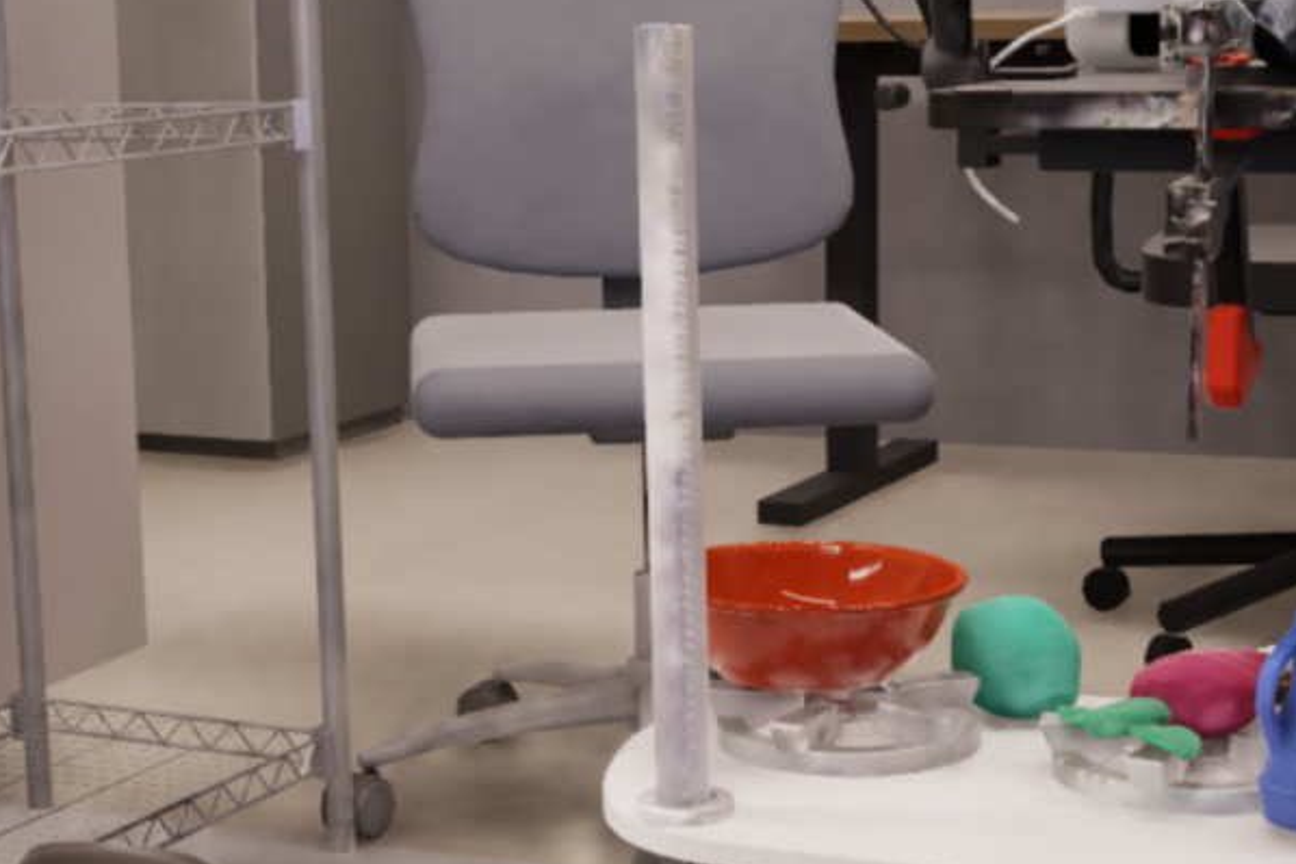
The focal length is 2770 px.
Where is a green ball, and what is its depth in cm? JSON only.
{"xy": [991, 648], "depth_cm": 138.7}
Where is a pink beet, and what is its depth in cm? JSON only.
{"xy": [1193, 700], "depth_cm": 126.8}
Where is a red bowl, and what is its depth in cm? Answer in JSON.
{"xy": [805, 622], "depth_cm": 132.2}
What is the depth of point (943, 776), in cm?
130.6
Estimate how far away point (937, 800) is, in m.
1.269
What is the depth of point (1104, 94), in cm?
152.1
